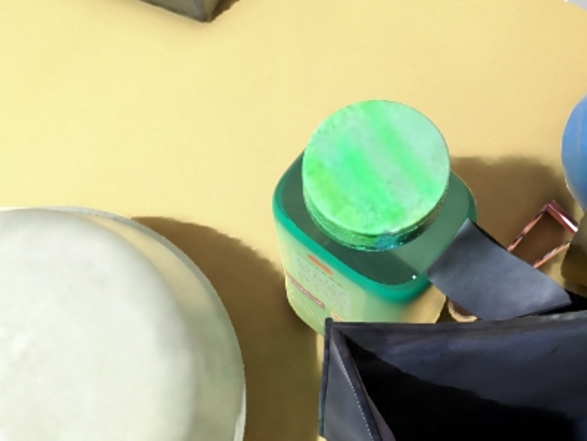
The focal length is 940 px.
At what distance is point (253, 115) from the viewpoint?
0.598 meters

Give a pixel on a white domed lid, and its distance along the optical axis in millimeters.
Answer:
[55,424], 387 millimeters

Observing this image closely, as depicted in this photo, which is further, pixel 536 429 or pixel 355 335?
pixel 536 429

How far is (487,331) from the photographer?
11.75 inches

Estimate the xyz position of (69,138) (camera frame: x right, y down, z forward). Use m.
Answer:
(-0.145, -0.053, 0.599)

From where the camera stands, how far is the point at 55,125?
1.979 ft

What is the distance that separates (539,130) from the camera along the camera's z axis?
583 mm

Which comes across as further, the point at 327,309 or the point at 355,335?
the point at 327,309

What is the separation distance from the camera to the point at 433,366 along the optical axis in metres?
0.327

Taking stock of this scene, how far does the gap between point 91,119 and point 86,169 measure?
0.116 ft

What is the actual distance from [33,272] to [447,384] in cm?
18.7

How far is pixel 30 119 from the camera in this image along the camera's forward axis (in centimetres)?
60.6

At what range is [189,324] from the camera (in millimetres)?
420

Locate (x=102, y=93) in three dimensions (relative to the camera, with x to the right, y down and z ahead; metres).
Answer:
(-0.126, -0.084, 0.610)

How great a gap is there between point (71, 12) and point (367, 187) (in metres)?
0.351

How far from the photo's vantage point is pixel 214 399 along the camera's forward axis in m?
0.423

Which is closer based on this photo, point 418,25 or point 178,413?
point 178,413

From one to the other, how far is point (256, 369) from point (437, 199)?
21.9cm
